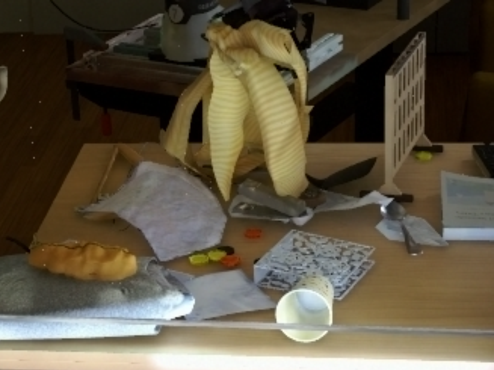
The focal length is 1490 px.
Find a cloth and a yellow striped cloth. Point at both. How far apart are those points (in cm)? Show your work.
Cloth: at (151, 188), depth ≈ 275.2 cm
Yellow striped cloth: at (250, 89), depth ≈ 257.3 cm
Offset in the image plane ≈ 22.8 cm
Depth offset = 275.2 − 257.3 = 17.9 cm
Straight-line distance = √(offset in the image plane² + depth offset²) = √(22.8² + 17.9²) = 29.0 cm
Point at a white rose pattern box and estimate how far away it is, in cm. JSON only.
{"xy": [260, 274], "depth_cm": 246.9}
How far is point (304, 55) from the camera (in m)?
2.61
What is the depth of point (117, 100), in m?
3.55
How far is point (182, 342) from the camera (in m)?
2.30
